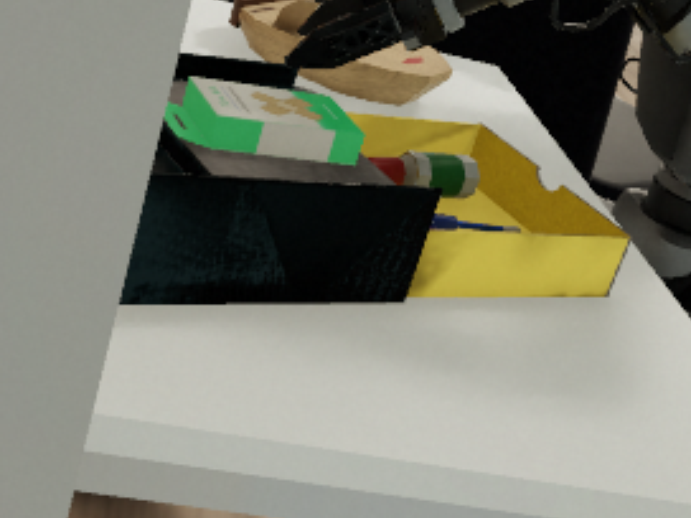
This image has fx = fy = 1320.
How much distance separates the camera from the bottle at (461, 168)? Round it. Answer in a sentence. The bottle at (461, 168) appears at a camera distance of 1.00 metres.
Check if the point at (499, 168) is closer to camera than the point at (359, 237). no
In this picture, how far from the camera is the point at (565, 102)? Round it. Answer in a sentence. The camera sees the point at (565, 102) at a depth of 2.15 metres.
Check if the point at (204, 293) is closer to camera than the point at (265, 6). yes
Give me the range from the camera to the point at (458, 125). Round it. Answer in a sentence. The camera is separated from the point at (458, 125) by 1.05 metres.
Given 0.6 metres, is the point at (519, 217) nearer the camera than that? no
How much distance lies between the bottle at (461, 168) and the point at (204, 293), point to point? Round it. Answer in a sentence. A string stretched from the bottle at (461, 168) to the point at (204, 293) would measure 0.31 metres.
